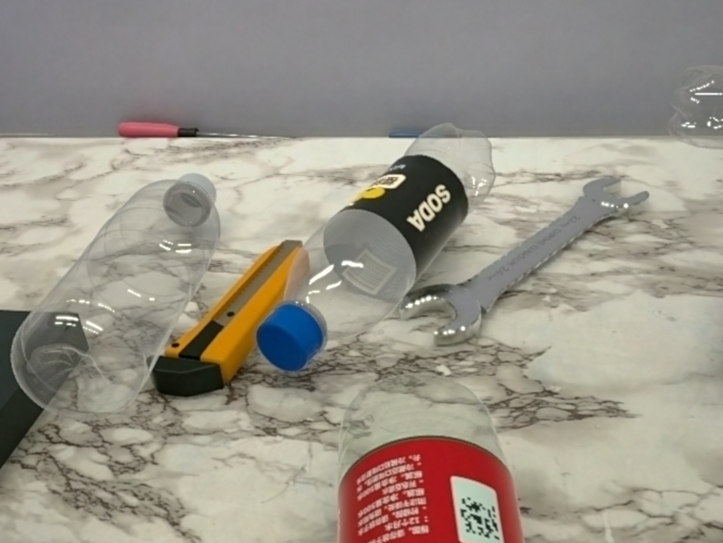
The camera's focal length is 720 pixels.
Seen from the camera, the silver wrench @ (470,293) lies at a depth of 413 mm.
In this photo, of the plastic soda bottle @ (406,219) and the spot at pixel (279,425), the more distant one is the plastic soda bottle @ (406,219).
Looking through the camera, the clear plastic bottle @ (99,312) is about 323 mm away.
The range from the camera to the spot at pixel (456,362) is 379 mm.
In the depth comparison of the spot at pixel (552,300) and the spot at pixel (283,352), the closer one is the spot at pixel (283,352).
